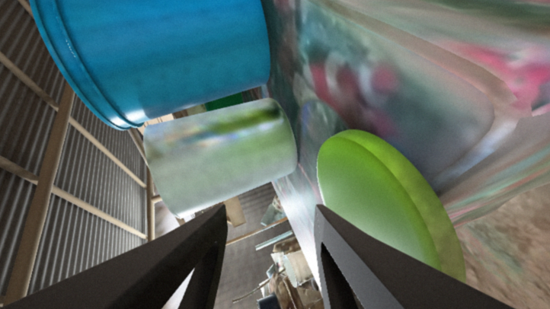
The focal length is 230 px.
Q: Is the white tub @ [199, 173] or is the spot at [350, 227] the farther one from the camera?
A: the white tub @ [199, 173]
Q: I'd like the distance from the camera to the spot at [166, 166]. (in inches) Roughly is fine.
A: 10 inches
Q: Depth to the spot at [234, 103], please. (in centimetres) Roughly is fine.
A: 62 centimetres
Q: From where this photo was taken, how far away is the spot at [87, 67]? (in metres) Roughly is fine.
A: 0.22 metres
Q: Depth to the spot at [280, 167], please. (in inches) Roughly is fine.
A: 12 inches
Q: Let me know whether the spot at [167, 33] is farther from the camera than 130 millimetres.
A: yep
